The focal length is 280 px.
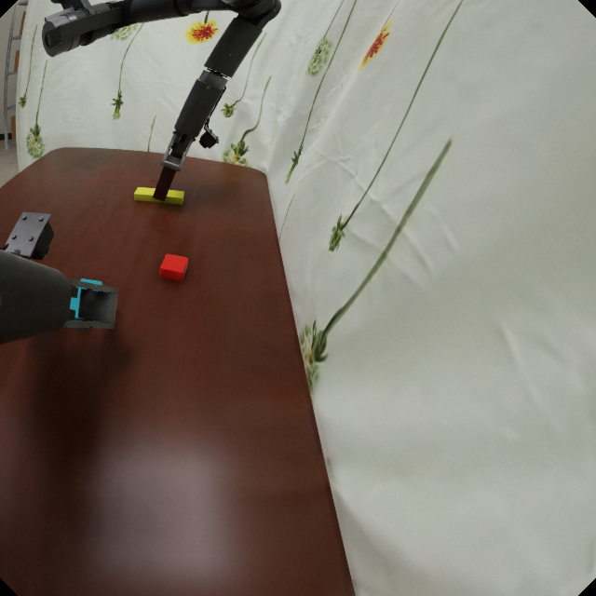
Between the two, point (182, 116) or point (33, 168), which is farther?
point (33, 168)

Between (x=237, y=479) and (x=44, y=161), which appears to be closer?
(x=237, y=479)

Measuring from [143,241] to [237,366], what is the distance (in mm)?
228

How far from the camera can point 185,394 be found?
9.03 inches

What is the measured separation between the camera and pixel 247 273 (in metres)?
0.373

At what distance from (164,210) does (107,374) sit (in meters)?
0.300

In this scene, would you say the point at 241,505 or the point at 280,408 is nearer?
the point at 241,505

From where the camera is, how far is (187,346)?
26.5 centimetres

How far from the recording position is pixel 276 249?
0.437m

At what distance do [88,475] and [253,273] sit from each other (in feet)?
1.007

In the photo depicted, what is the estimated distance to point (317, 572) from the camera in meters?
0.148

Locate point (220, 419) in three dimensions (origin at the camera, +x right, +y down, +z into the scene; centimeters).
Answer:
(-6.8, 10.6, 22.5)

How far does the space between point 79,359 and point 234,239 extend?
280 mm

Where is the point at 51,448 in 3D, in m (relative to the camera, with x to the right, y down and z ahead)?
(-0.199, 0.122, 0.142)

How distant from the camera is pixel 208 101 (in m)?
0.307

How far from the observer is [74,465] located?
144mm

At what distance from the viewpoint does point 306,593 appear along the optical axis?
0.432 feet
